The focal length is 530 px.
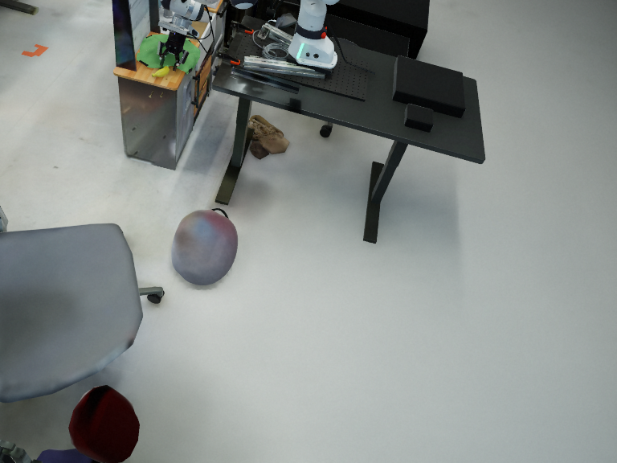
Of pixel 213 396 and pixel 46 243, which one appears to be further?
pixel 213 396

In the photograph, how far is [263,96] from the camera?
222.2cm

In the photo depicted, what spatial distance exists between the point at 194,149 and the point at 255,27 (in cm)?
77.4

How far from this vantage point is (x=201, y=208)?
8.896 ft

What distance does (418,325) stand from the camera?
8.321ft

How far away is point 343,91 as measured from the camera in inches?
92.12

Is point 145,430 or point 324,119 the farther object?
point 324,119

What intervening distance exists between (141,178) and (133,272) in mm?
931

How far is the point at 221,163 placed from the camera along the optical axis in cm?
293.9

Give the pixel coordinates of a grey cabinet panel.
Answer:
(185, 107)

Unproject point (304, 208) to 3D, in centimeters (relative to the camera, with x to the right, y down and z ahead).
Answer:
(-2.0, -12.4, 285.7)

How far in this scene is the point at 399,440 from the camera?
85.46 inches

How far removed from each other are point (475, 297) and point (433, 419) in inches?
28.76

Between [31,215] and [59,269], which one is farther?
[31,215]

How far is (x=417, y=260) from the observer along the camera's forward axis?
109.97 inches

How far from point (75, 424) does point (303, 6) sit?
1754 millimetres

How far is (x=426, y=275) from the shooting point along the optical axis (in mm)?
2742

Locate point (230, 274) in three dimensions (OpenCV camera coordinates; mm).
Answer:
(-371, 203, 2500)
